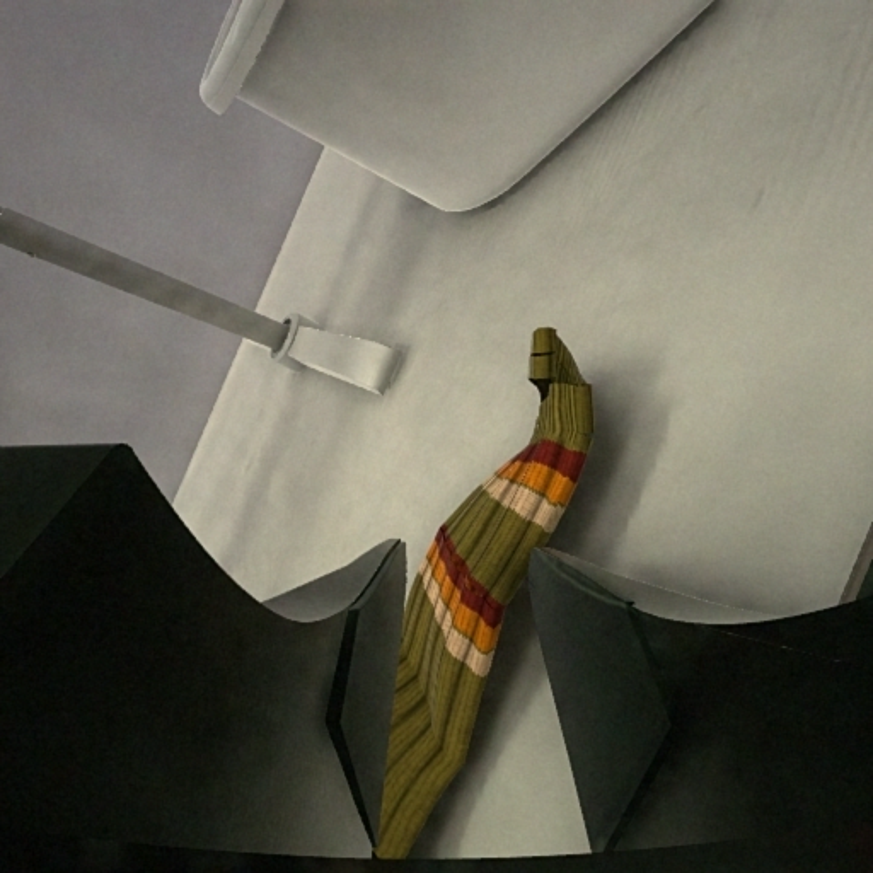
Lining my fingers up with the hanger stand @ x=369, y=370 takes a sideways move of 5.0cm to the left.
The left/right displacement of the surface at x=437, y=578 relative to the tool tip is 0.8cm to the left.
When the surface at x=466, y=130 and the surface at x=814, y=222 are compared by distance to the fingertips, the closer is the surface at x=814, y=222.
